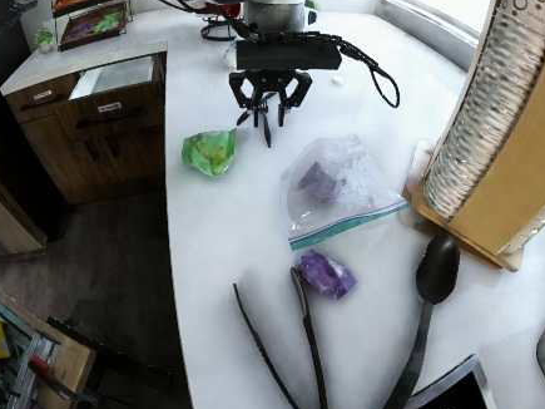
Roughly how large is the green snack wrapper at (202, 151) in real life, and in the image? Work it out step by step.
Real size ≈ 8.6 cm
Edge pixels: (181, 151), (234, 151)
Size in pixels = 234 - 181 = 53 px
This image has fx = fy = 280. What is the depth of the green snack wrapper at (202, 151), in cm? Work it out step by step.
Depth = focal length · real size / size in pixels = 280 · 8.6 / 53 = 45.4 cm
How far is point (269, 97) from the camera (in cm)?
58.8
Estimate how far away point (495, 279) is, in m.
0.272
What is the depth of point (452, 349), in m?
0.220
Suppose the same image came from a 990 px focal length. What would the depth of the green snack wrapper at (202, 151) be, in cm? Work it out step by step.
Depth = focal length · real size / size in pixels = 990 · 8.6 / 53 = 160.6 cm
